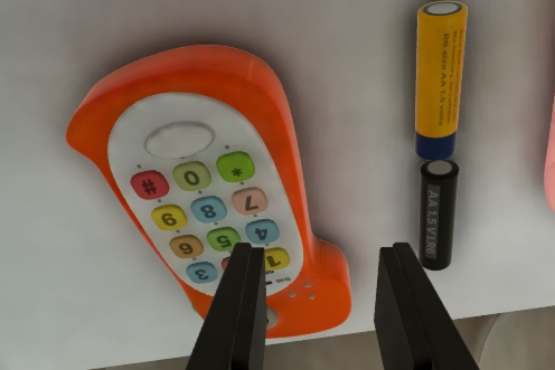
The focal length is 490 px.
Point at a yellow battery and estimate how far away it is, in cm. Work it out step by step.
Position in the image: (430, 140)
Endpoints: (438, 160), (442, 1)
Apparent size = sqrt((442 - 438)^2 + (160 - 1)^2) = 159 px
True size ≈ 5.0 cm
Distance from the camera = focal length * true size / apparent size = 490 * 5.0 / 159 = 15.4 cm
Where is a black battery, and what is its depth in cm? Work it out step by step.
Position in the image: (441, 202)
Endpoints: (418, 214), (455, 215)
Apparent size = sqrt((455 - 418)^2 + (215 - 214)^2) = 37 px
True size ≈ 1.4 cm
Distance from the camera = focal length * true size / apparent size = 490 * 1.4 / 37 = 18.5 cm
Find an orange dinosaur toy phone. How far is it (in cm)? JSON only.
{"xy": [177, 142], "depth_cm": 15.2}
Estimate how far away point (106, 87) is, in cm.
15.0
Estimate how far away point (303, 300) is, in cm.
20.9
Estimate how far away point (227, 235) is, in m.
0.18
